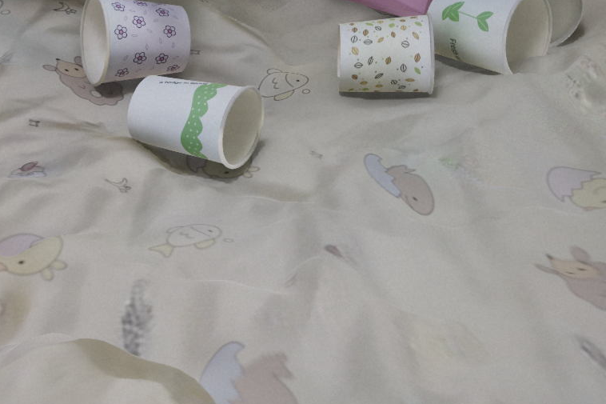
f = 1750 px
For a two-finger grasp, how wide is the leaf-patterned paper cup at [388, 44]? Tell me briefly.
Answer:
The leaf-patterned paper cup at [388, 44]: about 6 centimeters.
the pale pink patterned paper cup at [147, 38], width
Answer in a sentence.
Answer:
I'd estimate 6 centimeters.
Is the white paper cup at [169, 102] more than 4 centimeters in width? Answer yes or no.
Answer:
Yes
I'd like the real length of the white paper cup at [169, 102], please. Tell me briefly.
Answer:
Probably 10 centimeters.
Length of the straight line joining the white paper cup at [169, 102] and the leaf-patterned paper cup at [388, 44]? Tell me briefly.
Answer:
Straight line: 19 centimeters.
